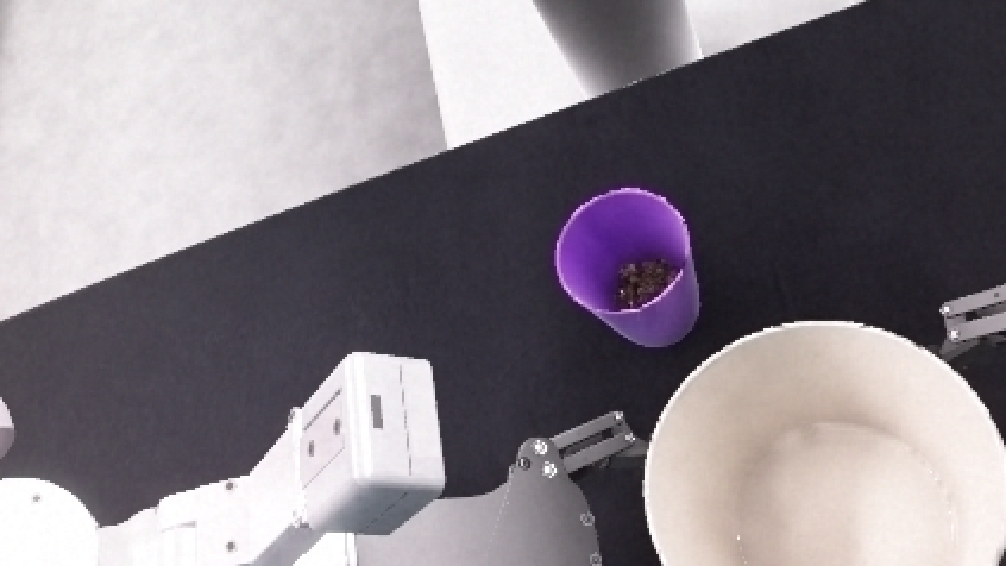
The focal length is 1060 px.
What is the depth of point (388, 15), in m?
1.72
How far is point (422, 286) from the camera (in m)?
0.63
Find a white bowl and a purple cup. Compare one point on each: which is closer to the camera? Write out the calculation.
White bowl: at (793, 548), depth ≈ 45.1 cm
Purple cup: at (588, 258), depth ≈ 53.5 cm
Compare the depths: 45.1 < 53.5
Closer to the camera: white bowl
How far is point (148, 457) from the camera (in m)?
0.66
